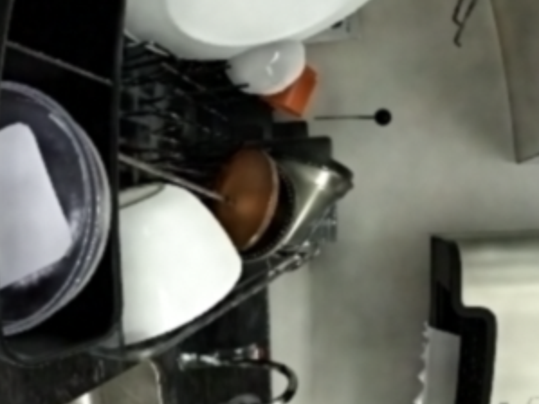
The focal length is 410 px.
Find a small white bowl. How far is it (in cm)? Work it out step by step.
Location: (265, 74)
Opposite edges: (231, 81), (304, 56)
Apparent size = sqrt((304 - 231)^2 + (81 - 56)^2) = 77 px
Physical size: about 6.8 cm
Distance from the camera = focal length * physical size / apparent size = 410 * 6.8 / 77 = 36.2 cm
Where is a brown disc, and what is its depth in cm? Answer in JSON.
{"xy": [235, 199], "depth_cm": 32.5}
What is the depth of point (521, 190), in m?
0.474
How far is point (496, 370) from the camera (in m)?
0.310
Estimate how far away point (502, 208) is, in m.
0.482
